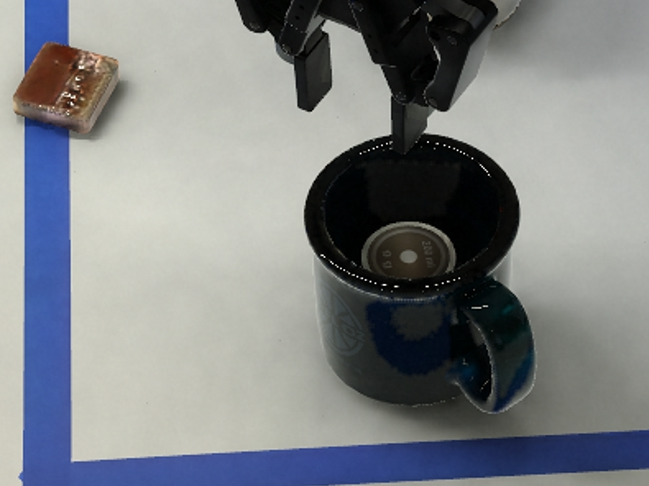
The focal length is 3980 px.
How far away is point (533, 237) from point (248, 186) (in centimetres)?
15.1

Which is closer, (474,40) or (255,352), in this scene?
(474,40)

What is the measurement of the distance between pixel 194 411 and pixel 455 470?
5.27 inches

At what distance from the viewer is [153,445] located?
1.950 meters

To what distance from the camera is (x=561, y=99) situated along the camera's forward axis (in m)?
2.095

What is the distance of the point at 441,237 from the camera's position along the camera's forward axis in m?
1.955

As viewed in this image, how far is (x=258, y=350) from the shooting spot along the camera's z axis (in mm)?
1988

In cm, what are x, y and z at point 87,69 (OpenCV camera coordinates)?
(-12.5, -9.1, 209.6)

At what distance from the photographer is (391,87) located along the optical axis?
72.85 inches

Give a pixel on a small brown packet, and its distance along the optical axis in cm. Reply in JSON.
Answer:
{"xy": [73, 94], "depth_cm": 208.6}

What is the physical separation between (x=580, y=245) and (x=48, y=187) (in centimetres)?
27.7

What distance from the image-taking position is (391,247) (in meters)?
1.951

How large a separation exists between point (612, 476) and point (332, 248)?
176mm

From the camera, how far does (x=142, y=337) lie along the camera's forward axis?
1995 millimetres

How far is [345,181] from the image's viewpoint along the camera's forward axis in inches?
76.65

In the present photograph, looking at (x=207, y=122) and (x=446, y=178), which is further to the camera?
(x=207, y=122)

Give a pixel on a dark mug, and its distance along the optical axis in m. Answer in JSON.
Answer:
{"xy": [377, 353], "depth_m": 1.935}

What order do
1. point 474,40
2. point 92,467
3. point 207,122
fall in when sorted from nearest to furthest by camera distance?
point 474,40 < point 92,467 < point 207,122

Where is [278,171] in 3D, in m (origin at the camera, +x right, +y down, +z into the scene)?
(-0.024, -0.037, 2.066)
